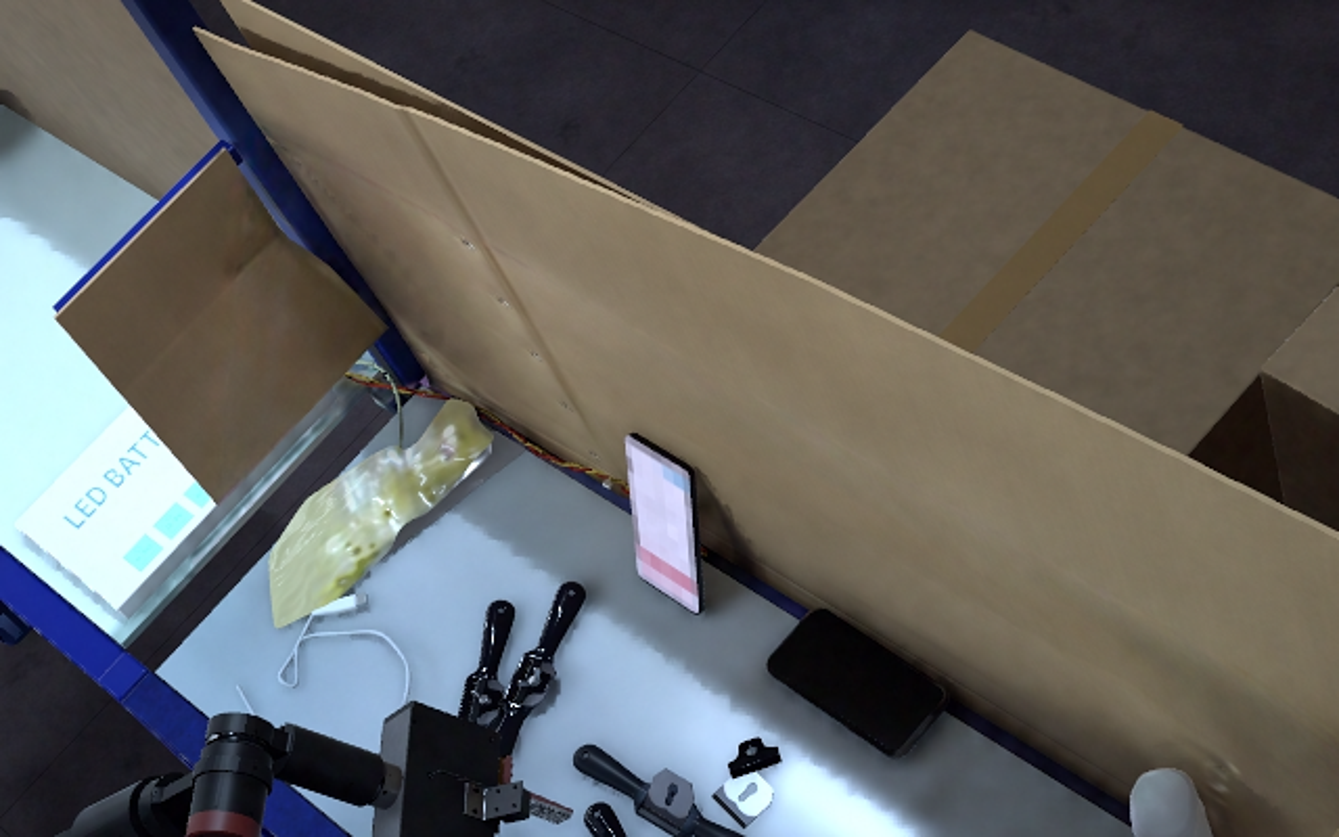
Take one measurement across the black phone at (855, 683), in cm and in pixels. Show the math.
True size ≈ 7.7 cm
Edge pixels: (831, 719), (882, 646)
Apparent size = √((882 - 831)² + (719 - 646)²) = 89 px
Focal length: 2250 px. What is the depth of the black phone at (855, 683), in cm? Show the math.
Distance = focal length × true size / apparent size = 2250 × 7.7 / 89 = 194.7 cm
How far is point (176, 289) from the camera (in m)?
1.97
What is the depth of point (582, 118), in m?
3.48
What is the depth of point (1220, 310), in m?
2.39
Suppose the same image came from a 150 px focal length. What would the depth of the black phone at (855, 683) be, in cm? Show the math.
Distance = focal length × true size / apparent size = 150 × 7.7 / 89 = 13.0 cm
